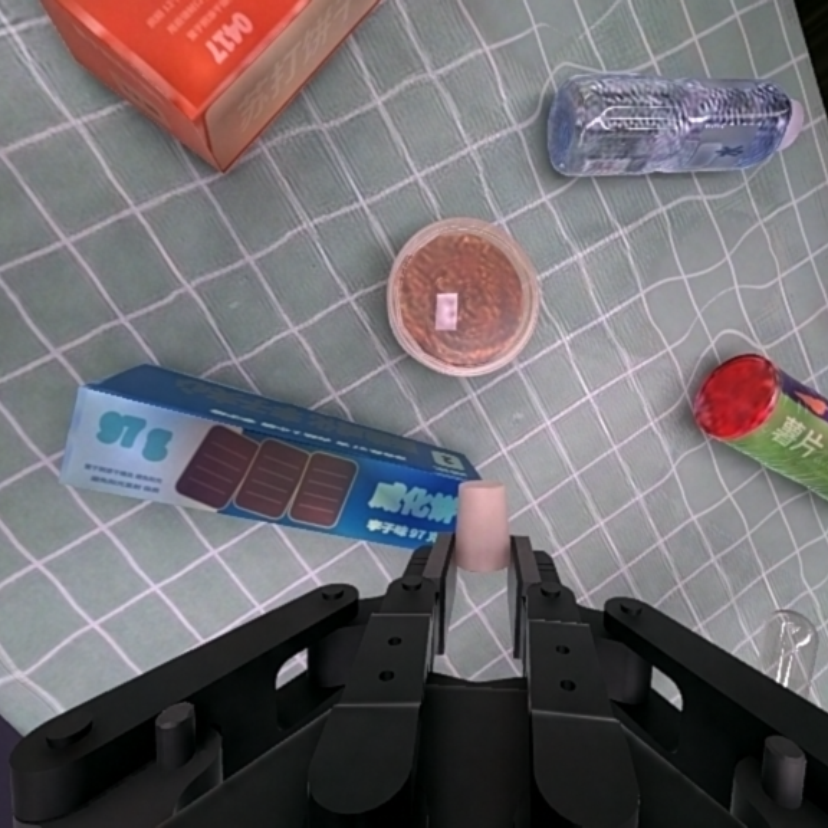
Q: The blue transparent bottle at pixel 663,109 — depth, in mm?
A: 253 mm
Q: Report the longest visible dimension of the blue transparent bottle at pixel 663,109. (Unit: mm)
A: 156 mm
